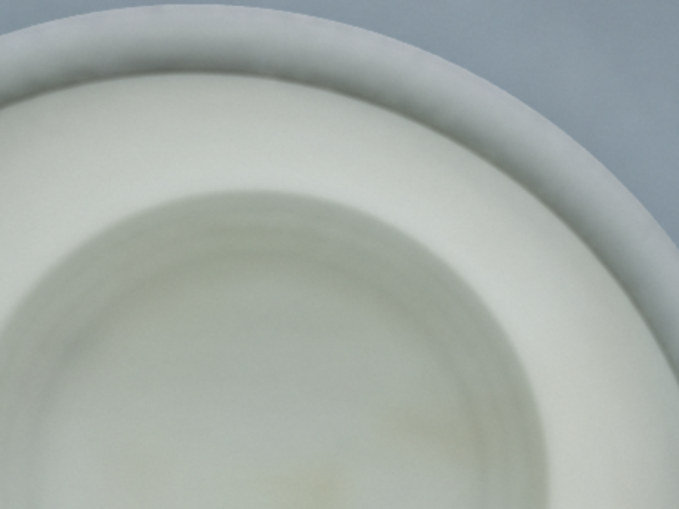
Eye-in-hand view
* **depth reading for the point at [503, 105]:** 7.2 centimetres
* **farther target (the point at [302, 466], the point at [240, 110]):** The point at [302, 466]
* **camera range to the point at [471, 98]:** 7.2 centimetres
* **the point at [275, 33] vs the point at [534, 412] nearer:** The point at [275, 33]
